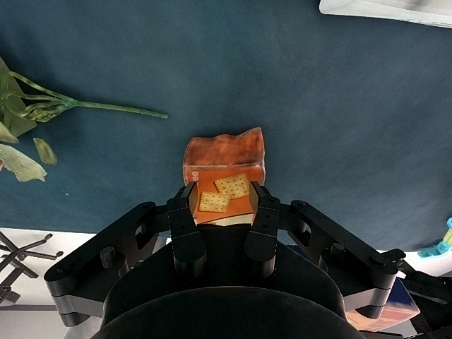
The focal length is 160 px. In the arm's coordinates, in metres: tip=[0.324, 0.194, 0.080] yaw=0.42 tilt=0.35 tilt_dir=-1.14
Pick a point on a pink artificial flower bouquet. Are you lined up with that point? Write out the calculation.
Pink artificial flower bouquet: pixel (12, 102)
Spot straight below the gripper: (223, 181)
Offset right in the image ≈ -0.199 m
Offset up in the image ≈ 0.070 m
Image right, in the arm's axes = (cos(yaw), sin(yaw)) = (cos(0.42), sin(0.42)) = (0.913, 0.408)
Image up, in the arm's axes = (-sin(yaw), cos(yaw)) = (-0.408, 0.913)
Move = offset right · image right + offset up · image up = -0.199 · (0.913, 0.408) + 0.070 · (-0.408, 0.913) = (-0.210, -0.017) m
Goal = tip + move = (0.324, 0.194) + (-0.210, -0.017) = (0.114, 0.177) m
Distance to move = √((-0.210)² + (-0.017)²) = 0.211 m
Lined up (within 0.02 m)? 0.211 ≥ 0.02, so no
